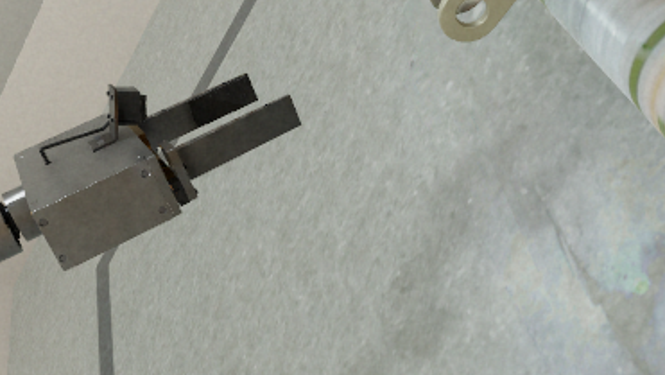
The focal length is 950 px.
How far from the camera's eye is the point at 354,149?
1.558 m

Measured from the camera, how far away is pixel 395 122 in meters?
1.470

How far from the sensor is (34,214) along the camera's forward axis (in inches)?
23.42

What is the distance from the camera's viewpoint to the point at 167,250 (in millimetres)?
2180

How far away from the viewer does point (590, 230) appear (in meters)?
1.021

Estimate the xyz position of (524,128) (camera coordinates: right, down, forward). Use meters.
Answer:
(0.240, -0.074, 1.184)

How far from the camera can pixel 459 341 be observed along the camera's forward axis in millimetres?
1154

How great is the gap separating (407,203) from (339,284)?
183 mm

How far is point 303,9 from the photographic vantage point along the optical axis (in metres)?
1.943

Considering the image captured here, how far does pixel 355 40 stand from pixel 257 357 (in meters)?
0.576

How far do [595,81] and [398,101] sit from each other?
1.433ft

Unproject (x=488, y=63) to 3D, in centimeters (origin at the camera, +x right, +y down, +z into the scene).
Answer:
(21.3, -16.9, 130.1)

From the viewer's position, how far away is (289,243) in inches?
65.03

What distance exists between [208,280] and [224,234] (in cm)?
9.8

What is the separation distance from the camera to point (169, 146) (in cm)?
62.9

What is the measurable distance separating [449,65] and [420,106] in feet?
0.250

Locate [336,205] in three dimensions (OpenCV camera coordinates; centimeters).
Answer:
(0.6, 2.9, 154.9)

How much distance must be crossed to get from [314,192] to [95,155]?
0.981m
